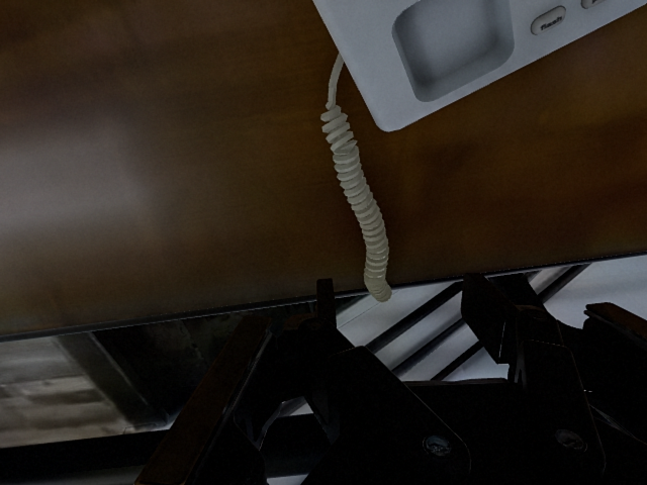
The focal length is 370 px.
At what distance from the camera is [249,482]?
0.228 feet

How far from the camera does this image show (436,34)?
0.480 ft

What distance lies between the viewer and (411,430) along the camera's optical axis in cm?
7.4

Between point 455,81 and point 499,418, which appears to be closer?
point 499,418

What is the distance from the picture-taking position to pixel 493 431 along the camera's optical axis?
0.081 metres

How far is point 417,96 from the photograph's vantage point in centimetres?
15.5

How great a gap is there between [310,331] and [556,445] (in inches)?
2.65

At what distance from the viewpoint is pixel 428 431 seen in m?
0.074

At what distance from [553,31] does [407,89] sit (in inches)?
2.25

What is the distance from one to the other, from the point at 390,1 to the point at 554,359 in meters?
0.121

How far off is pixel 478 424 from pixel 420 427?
1.8 cm

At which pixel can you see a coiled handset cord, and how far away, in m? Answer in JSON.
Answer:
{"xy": [371, 233], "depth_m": 0.204}

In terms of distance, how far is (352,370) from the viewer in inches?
3.62

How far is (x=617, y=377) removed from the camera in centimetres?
11.5

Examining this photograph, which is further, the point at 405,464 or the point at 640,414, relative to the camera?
the point at 640,414

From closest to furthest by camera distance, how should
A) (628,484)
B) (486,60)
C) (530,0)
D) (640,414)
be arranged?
1. (628,484)
2. (640,414)
3. (530,0)
4. (486,60)

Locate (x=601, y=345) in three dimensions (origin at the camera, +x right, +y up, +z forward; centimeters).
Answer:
(8.3, -3.1, 11.2)

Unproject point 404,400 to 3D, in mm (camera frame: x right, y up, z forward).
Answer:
(18, -35, 82)
